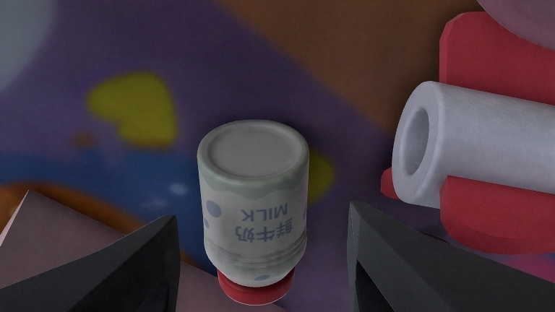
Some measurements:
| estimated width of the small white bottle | 25 mm. |
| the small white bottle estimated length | 48 mm. |
